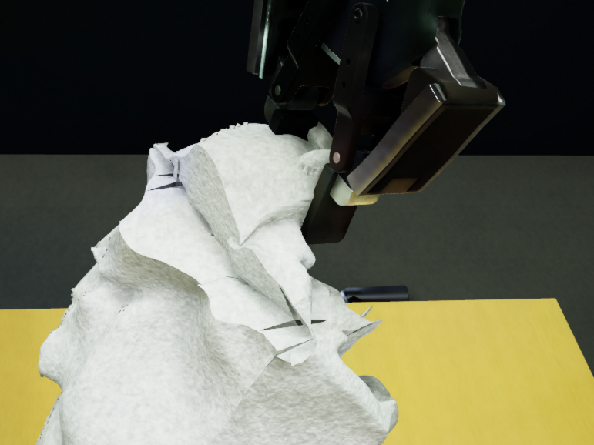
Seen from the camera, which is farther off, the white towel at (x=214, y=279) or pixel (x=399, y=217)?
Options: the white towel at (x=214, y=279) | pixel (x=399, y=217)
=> pixel (x=399, y=217)
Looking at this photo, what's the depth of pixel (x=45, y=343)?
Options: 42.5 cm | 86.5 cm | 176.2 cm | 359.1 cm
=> 42.5 cm
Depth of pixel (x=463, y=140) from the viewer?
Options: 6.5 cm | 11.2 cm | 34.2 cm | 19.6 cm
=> 34.2 cm
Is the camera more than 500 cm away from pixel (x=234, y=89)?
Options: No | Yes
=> No
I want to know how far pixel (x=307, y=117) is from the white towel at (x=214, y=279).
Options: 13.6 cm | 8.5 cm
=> 8.5 cm
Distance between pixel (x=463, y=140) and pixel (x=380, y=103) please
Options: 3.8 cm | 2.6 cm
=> 3.8 cm
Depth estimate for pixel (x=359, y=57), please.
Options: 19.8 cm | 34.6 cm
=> 34.6 cm
